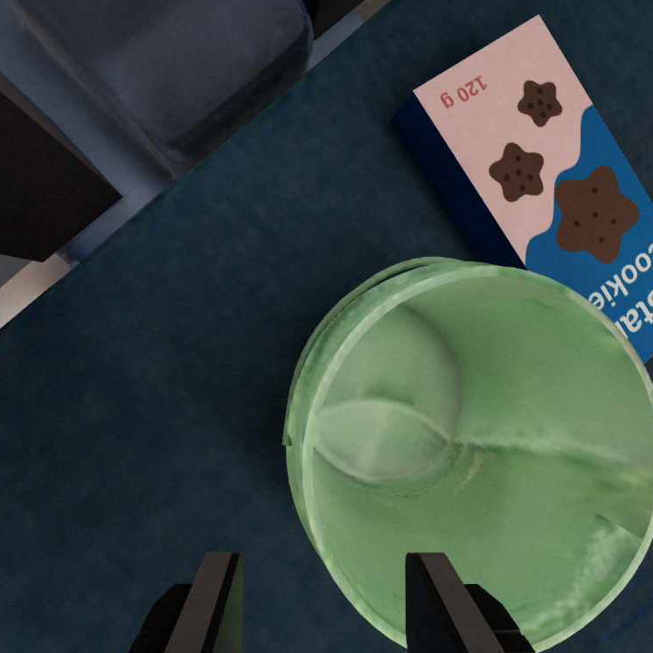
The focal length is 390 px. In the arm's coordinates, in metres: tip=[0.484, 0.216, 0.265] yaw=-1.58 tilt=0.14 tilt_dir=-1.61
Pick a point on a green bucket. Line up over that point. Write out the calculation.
Green bucket: pixel (558, 457)
Where the gripper would land: (269, 395)
Gap right in the image ≈ 0.138 m
Gap up in the image ≈ -0.018 m
Image right, in the arm's axes = (cos(yaw), sin(yaw)) = (cos(-1.58), sin(-1.58)) = (-0.009, -1.000)
Image up, in the arm's axes = (-sin(yaw), cos(yaw)) = (1.000, -0.009)
Move = gap right × image right + gap up × image up = 0.138 × (-0.009, -1.000) + (-0.018) × (1.000, -0.009) = (-0.019, -0.138) m
Target = tip + move = (0.484, 0.216) + (-0.019, -0.138) = (0.465, 0.078) m
Distance to move = √((-0.019)² + (-0.138)²) = 0.139 m
Lined up before moving (within 0.02 m)? 0.139 ≥ 0.02, so no
